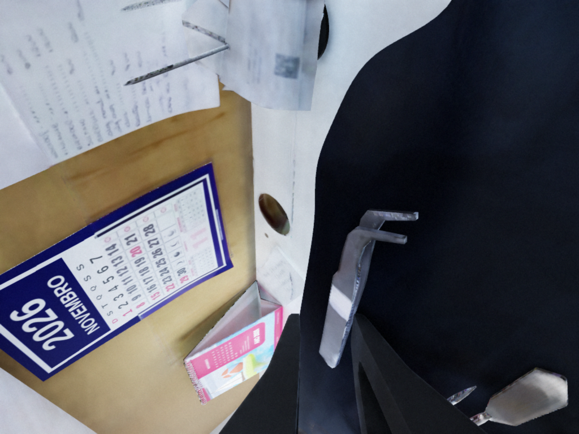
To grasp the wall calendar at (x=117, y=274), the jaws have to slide left.
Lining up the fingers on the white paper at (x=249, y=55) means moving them 38 mm to the left and 57 mm up.
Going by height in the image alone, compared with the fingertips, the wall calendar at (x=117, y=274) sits higher.
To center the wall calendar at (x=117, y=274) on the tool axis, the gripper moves 184 mm to the left and 154 mm down.
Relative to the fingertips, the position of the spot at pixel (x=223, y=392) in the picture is lower.
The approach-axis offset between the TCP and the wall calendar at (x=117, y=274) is 215 mm.
